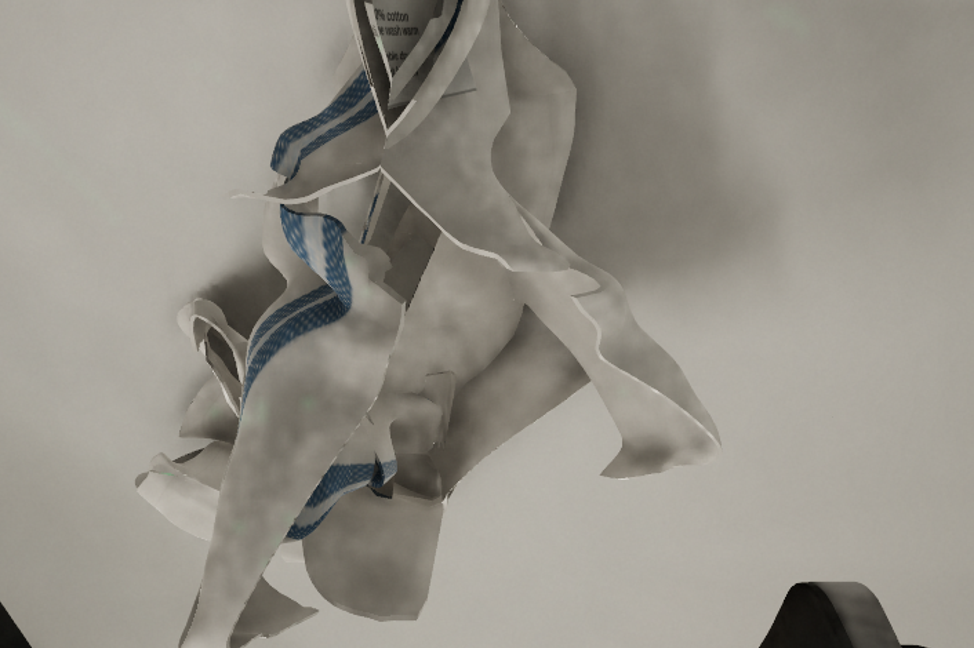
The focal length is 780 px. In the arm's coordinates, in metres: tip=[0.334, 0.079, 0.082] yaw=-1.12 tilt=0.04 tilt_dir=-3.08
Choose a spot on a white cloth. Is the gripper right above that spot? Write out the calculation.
White cloth: at (444, 77)
Going straight down, the gripper lands at: (442, 92)
Error right in the image ≈ 0.001 m
Error up in the image ≈ 0.009 m
Image right, in the arm's axes = (cos(yaw), sin(yaw)) = (cos(-1.12), sin(-1.12)) = (0.436, -0.900)
Image up, in the arm's axes = (-sin(yaw), cos(yaw)) = (0.900, 0.436)
Move = error right * image right + error up * image up = 0.001 * (0.436, -0.900) + 0.009 * (0.900, 0.436) = (0.009, 0.003) m
Target = tip + move = (0.334, 0.079) + (0.009, 0.003) = (0.343, 0.082) m
Distance to move = sqrt(0.009^2 + 0.003^2) = 0.009 m
Lined up (within 0.02 m)? 0.009 < 0.02, so yes
